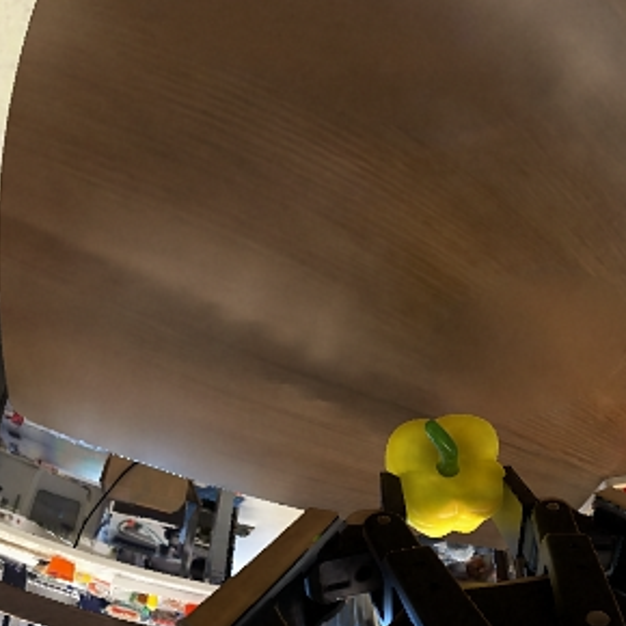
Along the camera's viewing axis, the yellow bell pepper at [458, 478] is 13.8 centimeters out.
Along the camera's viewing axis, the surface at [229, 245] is 15.8 centimeters out.
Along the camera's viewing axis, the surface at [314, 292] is 17.1 centimeters out.
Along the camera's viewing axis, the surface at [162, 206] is 14.8 centimeters out.
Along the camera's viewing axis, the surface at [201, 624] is 6.4 centimeters out.
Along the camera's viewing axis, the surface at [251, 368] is 20.3 centimeters out.
